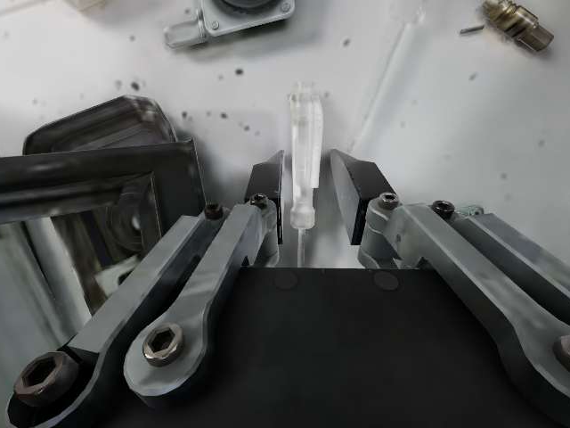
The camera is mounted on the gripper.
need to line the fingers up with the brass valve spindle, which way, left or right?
right
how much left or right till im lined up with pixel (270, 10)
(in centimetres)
2.0 cm to the left
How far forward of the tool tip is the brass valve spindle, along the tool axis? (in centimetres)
1.8 cm
